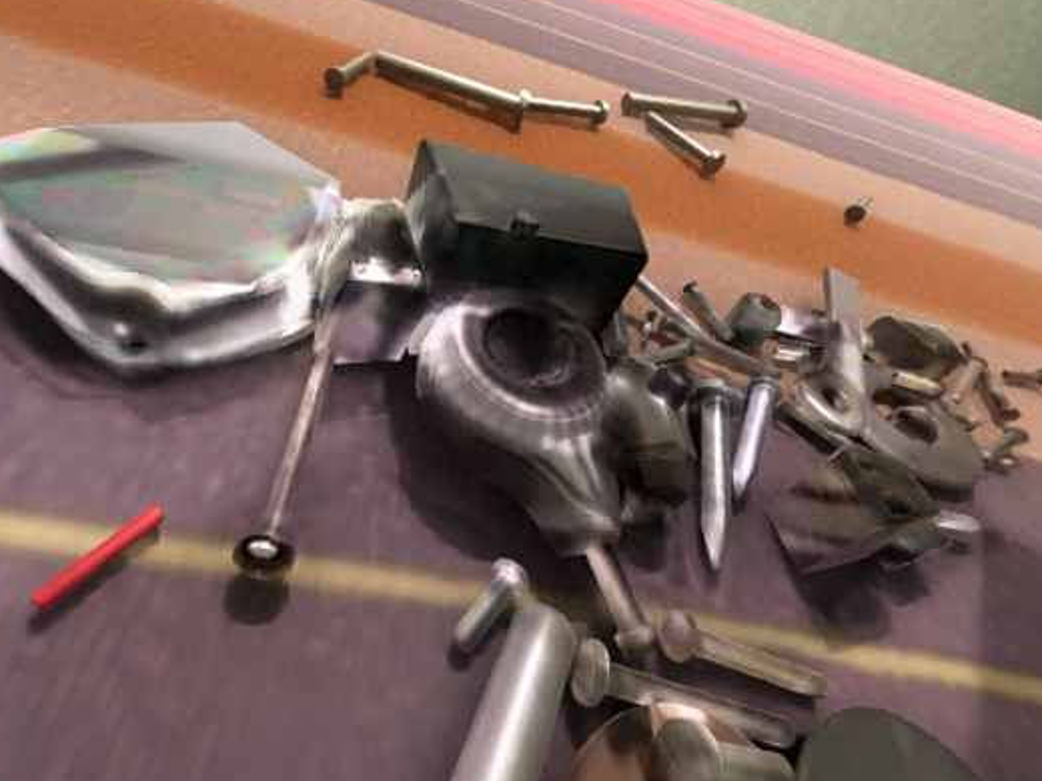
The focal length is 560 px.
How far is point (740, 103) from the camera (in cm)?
18.4
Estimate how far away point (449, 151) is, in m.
0.072
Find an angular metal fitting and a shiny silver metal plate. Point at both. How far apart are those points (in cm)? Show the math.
Angular metal fitting: pixel (892, 505), depth ≈ 6.6 cm
Shiny silver metal plate: pixel (59, 213), depth ≈ 6.1 cm
Gap across the image ≈ 10.0 cm
Depth gap = 6.6 - 6.1 = 0.5 cm
Straight-line distance = √(gap across the image² + depth gap²) = √(10.0² + 0.5²) = 10.0 cm
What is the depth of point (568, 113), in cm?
15.2
